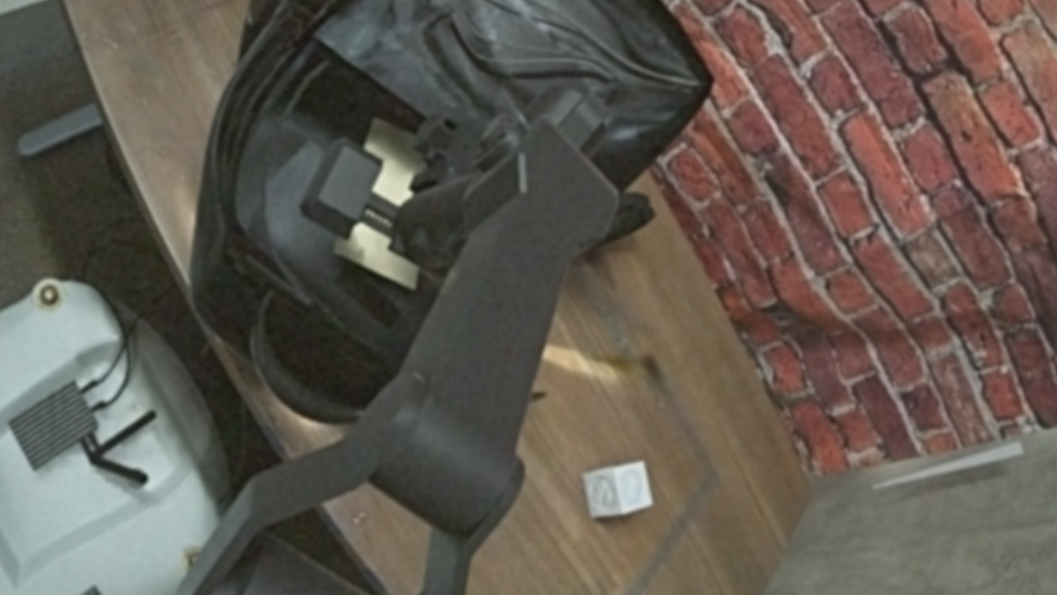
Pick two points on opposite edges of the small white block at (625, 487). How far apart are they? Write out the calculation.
Physical span ≈ 7.3 cm
Edges: (588, 496), (648, 483)
Span in the image = √((648 - 588)² + (496 - 483)²) = 61 px
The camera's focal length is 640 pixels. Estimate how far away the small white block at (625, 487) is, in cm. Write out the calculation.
Distance from the camera = focal length × physical span / span in the image = 640 × 7.3 / 61 = 76.6 cm
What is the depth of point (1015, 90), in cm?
66.4
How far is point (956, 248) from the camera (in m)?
0.802
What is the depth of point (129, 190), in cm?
112.2
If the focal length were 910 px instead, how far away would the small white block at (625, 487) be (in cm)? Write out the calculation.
Distance from the camera = focal length × physical span / span in the image = 910 × 7.3 / 61 = 108.9 cm
